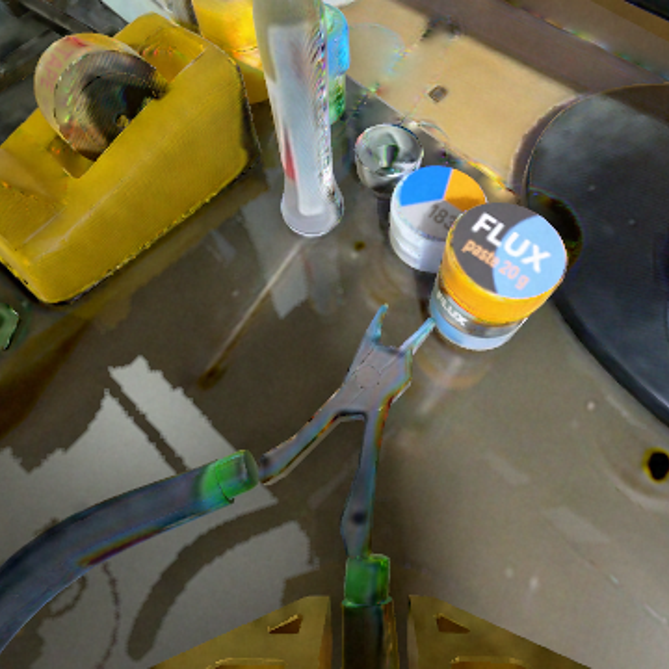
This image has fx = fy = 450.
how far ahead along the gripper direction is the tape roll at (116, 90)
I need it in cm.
~10 centimetres.
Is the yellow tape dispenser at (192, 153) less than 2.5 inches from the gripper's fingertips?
Nope.
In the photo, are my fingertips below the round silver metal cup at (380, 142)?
Yep.
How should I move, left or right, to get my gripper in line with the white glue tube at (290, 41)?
Left.
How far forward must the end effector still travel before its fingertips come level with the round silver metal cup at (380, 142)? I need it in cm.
~12 centimetres.
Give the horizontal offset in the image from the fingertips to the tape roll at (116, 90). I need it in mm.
Left: 85 millimetres.
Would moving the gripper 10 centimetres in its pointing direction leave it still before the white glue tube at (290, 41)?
Nope.
